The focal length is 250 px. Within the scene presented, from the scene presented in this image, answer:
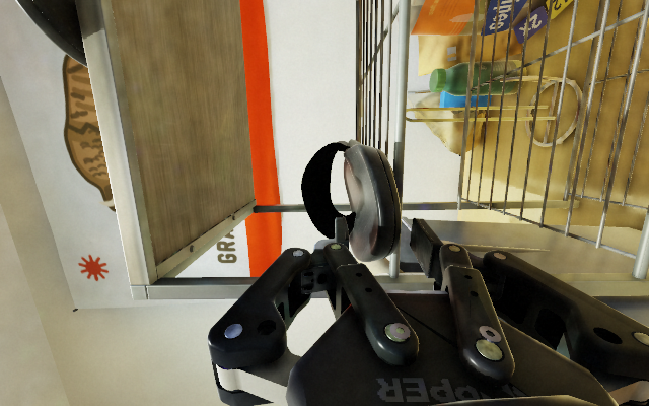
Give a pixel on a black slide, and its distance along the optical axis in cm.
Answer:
(378, 219), 14.5 cm

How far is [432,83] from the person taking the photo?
65.3 centimetres

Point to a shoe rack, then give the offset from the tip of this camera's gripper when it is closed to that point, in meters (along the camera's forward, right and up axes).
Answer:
(192, 180), offset (0.098, -0.178, 0.042)

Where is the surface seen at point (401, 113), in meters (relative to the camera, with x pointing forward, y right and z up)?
(0.176, 0.054, 0.063)

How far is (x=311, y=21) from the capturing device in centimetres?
78.3

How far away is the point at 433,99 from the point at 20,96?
4.457 feet

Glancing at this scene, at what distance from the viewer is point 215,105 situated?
325 mm

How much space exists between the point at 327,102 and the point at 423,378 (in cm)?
86.6

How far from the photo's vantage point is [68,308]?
105.2 centimetres

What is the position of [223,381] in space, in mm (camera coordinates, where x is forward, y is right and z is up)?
(76, -31, -54)

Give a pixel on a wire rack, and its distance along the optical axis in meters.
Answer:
[550, 118], 0.503 meters

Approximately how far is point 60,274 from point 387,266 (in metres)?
1.34

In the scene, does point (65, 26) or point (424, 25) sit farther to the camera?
point (424, 25)

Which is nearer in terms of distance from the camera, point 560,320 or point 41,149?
point 560,320

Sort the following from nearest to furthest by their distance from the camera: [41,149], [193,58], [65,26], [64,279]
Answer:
[65,26] < [193,58] < [41,149] < [64,279]

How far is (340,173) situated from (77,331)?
1.32m

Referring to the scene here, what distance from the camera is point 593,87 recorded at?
8.98 inches

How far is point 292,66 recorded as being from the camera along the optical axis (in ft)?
2.67

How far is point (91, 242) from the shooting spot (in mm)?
968

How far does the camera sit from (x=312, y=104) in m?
0.84
